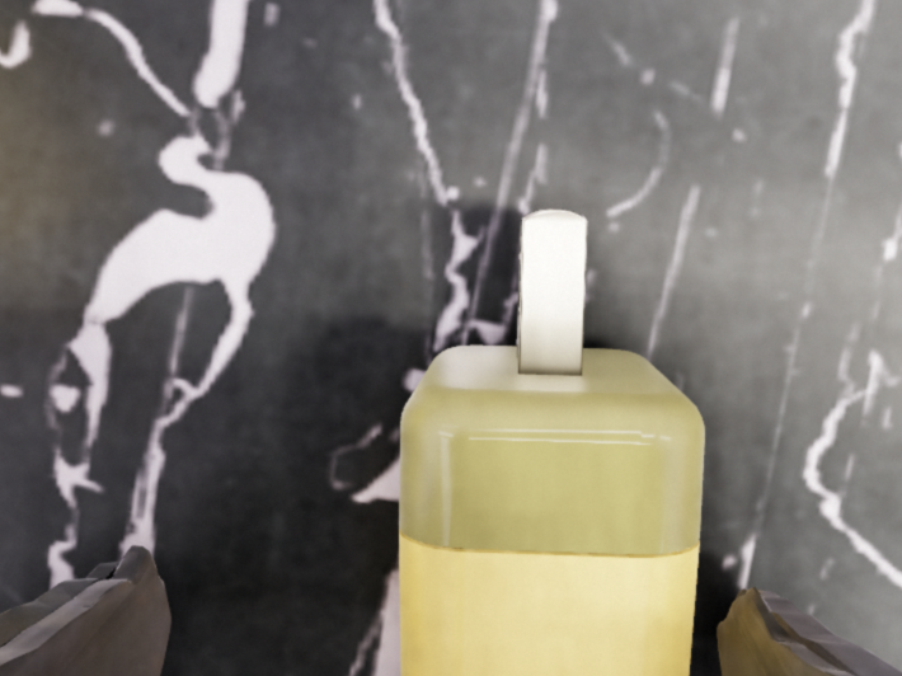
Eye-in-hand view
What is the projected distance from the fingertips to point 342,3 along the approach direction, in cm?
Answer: About 5.2 centimetres.
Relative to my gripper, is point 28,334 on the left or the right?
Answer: Left.
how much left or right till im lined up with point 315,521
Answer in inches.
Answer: Left 0.7 inches.
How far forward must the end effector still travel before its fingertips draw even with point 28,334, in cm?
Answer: About 2.8 centimetres.
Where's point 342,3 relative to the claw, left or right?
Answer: Left.
